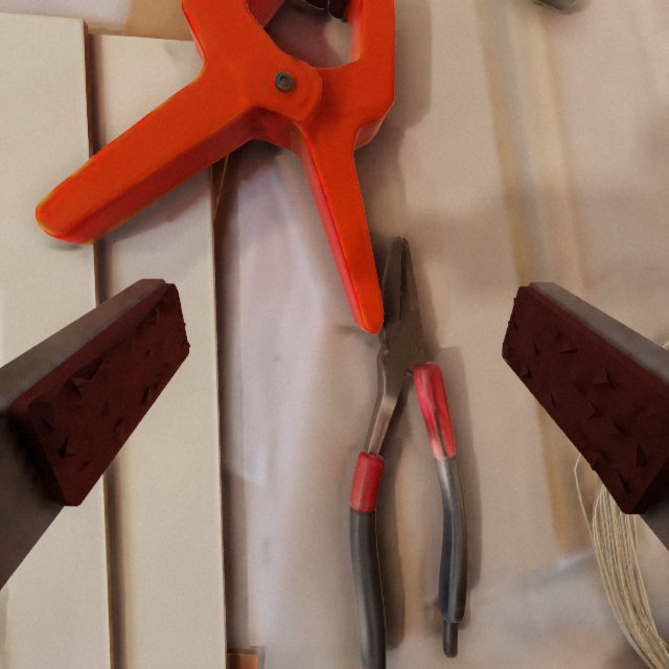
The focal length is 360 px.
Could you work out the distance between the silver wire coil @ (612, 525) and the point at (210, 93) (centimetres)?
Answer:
24.0
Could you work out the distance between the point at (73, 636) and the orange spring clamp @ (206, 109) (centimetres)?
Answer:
19.3
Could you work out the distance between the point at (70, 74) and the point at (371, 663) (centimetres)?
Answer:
25.2
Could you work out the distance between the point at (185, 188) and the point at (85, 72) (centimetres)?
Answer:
5.1
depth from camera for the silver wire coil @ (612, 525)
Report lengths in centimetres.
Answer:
16.3
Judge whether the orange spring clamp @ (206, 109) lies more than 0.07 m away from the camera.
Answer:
Yep.
